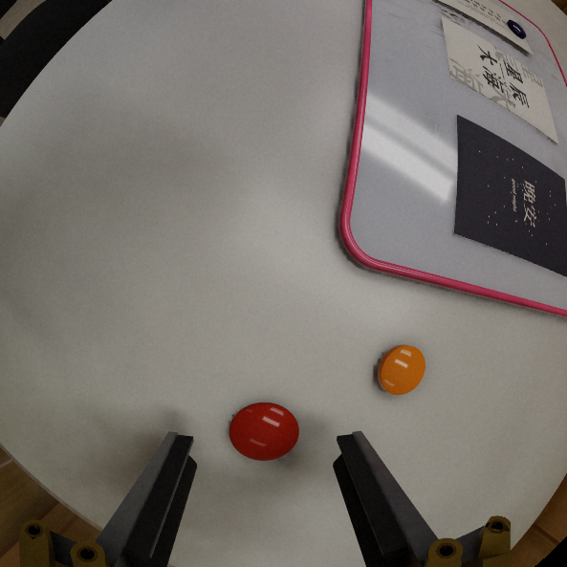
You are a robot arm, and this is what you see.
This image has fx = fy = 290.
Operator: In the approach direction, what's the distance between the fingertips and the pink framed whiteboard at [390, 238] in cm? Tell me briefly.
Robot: Close to 3.4 cm.
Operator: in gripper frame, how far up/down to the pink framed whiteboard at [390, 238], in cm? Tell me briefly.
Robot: It's 10.1 cm up in the gripper's frame.
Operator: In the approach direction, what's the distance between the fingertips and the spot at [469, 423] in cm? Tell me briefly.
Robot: Close to 2.5 cm.
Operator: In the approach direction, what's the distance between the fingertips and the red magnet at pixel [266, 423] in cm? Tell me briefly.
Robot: Close to 1.9 cm.
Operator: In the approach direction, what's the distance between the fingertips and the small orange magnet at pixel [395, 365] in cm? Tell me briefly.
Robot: Close to 2.2 cm.
